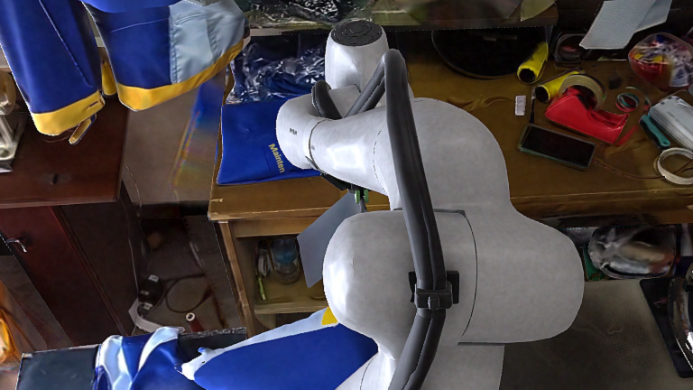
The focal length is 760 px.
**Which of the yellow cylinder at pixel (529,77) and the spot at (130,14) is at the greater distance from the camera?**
the yellow cylinder at pixel (529,77)

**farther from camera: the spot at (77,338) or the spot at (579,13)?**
the spot at (77,338)

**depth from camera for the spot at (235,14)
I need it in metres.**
approximately 1.36 m

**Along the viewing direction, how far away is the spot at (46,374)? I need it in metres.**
approximately 1.70 m

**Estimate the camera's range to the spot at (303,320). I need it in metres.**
approximately 1.50 m

